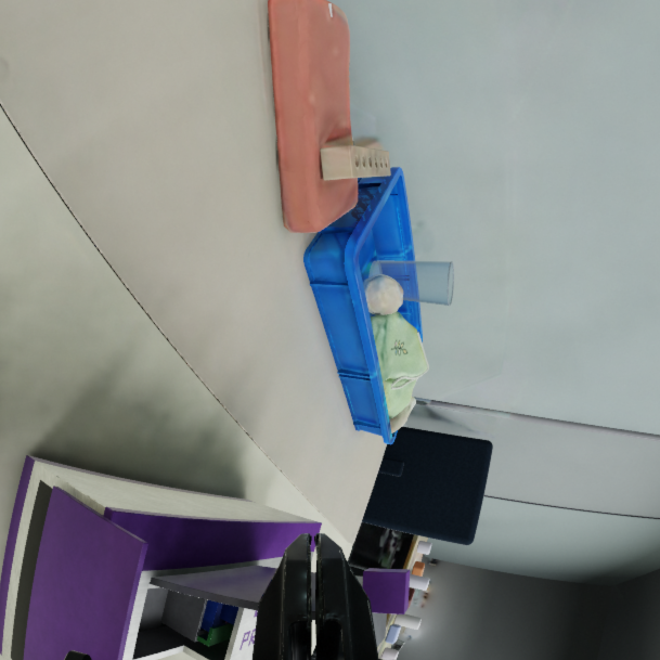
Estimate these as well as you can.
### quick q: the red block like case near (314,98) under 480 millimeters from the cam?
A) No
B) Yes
B

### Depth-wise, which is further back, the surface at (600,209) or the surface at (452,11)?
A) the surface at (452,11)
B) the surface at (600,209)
B

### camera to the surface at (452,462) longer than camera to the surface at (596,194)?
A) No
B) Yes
B

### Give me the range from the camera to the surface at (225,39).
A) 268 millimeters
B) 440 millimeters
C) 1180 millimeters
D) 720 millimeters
A

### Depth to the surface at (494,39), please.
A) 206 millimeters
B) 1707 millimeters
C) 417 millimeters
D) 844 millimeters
C

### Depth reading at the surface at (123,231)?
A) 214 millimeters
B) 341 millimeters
A

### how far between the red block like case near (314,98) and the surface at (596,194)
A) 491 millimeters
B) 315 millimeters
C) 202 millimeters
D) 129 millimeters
A

